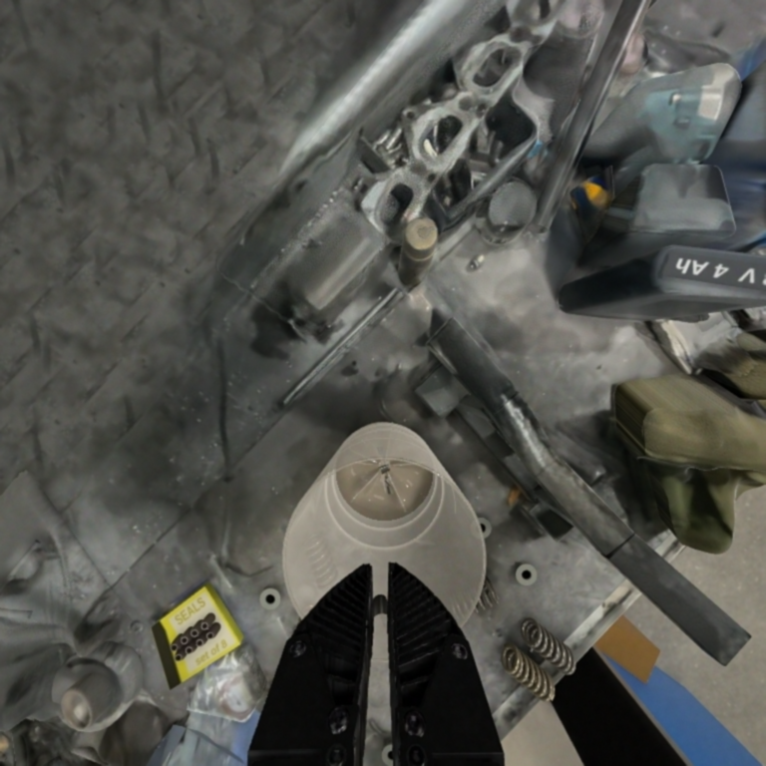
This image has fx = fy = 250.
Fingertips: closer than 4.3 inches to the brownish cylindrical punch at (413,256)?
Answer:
no
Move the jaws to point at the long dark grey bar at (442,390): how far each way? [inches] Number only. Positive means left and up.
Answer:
[-2.8, 4.5]
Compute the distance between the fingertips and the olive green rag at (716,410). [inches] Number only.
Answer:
13.8
